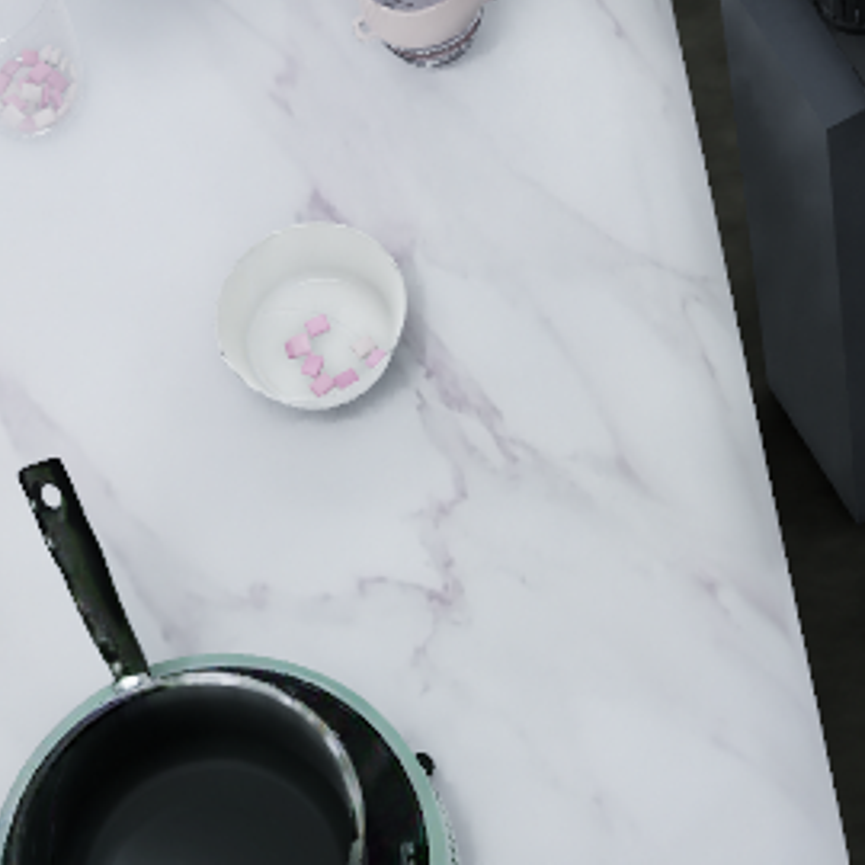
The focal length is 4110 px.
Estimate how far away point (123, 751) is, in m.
2.407
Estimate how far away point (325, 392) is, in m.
2.576
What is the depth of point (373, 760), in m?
2.408
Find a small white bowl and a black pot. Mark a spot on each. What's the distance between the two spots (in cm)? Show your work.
Small white bowl: pixel (347, 286), depth ~ 261.0 cm
Black pot: pixel (181, 741), depth ~ 242.1 cm
Difference in the image plane ~ 28.8 cm
Depth difference = 261.0 - 242.1 = 18.9 cm
Total distance = sqrt(difference in the image plane**2 + depth difference**2) = sqrt(28.8**2 + 18.9**2) = 34.4 cm
